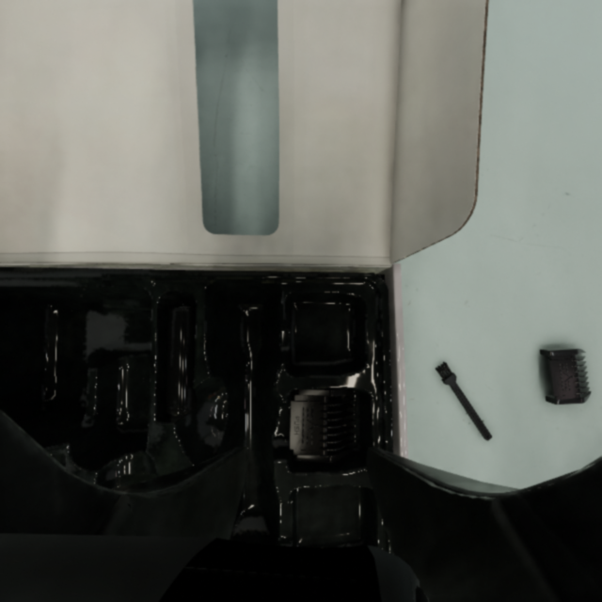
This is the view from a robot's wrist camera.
Report the depth difference of the small black cleaning brush @ [465, 402] with respect to the black guide comb @ [306, 419]. In mm, please. Reply in plain English.
It's 52 millimetres farther away.

farther from camera: point [218, 400] or point [157, 274]? Reply in plain English.
Point [218, 400], it's more distant.

How far away from the viewer does point [111, 74] sit? In mm, please. Reply in plain English.
About 122 millimetres from the camera.

What distance is there between point [562, 365] and point [282, 280]? In mm, please. Reply in plain English.
Around 263 millimetres.

Check whether the distance from the camera to point [64, 83] is below 300 millimetres. Reply YES or NO.
YES.

